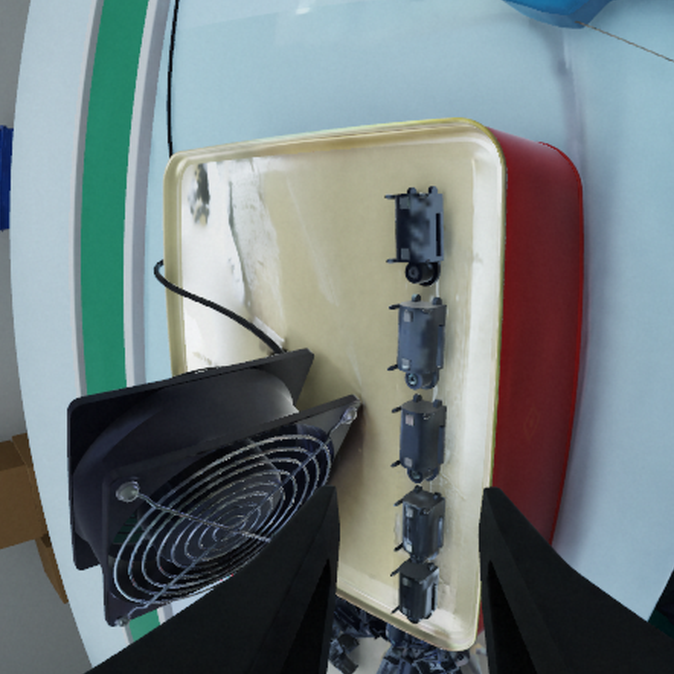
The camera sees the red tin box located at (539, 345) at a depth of 203 millimetres.
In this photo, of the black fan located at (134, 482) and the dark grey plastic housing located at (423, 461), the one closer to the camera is the black fan.
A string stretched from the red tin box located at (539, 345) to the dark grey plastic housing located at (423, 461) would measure 64 millimetres.
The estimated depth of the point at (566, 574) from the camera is 66 millimetres.
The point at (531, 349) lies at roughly 200 millimetres from the camera.
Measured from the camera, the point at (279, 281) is 270 millimetres away.
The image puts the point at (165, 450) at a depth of 191 millimetres.
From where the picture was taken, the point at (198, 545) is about 222 millimetres away.
